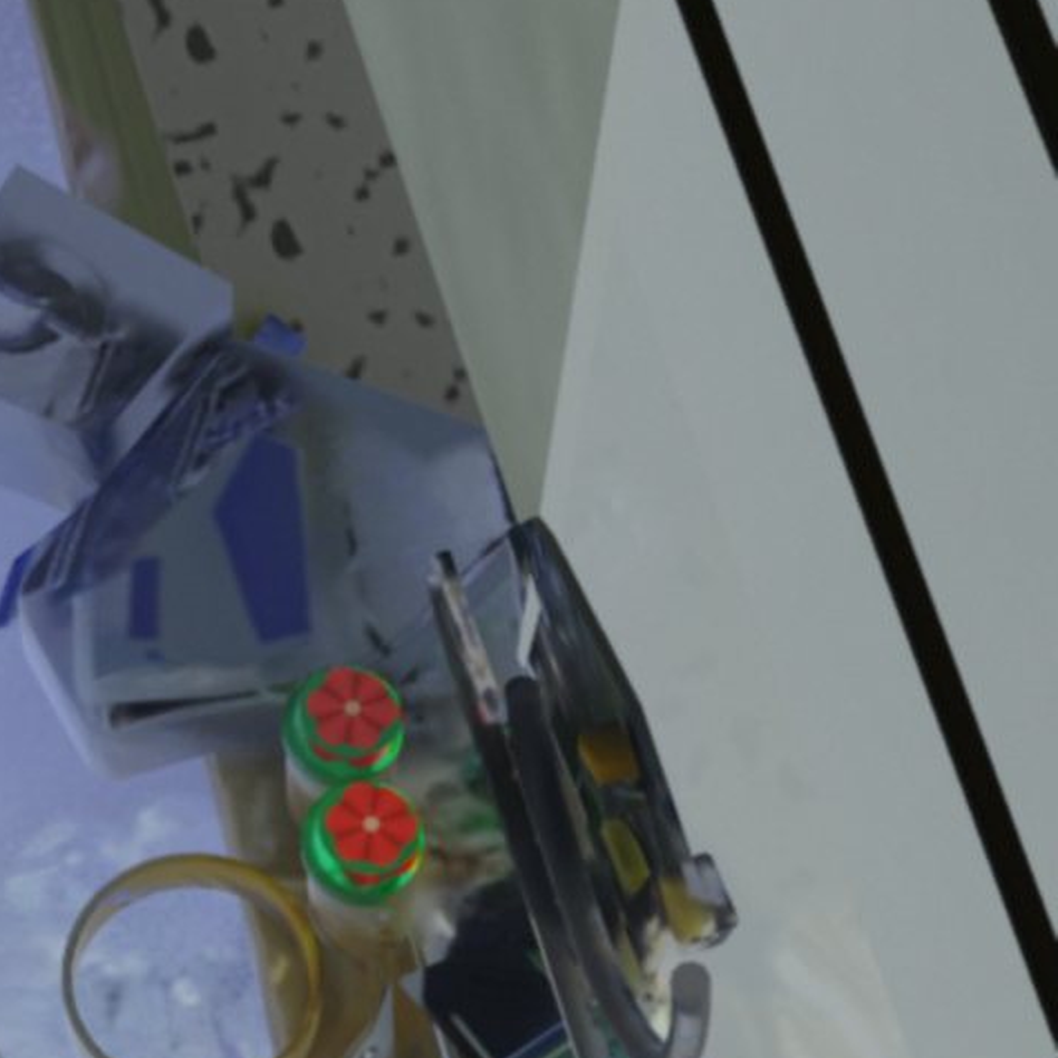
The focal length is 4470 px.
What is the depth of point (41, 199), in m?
1.50
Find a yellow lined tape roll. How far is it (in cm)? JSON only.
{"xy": [197, 873], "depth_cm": 148.3}
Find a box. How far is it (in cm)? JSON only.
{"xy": [25, 393], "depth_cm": 147.5}
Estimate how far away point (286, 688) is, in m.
1.48
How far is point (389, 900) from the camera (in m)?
1.43
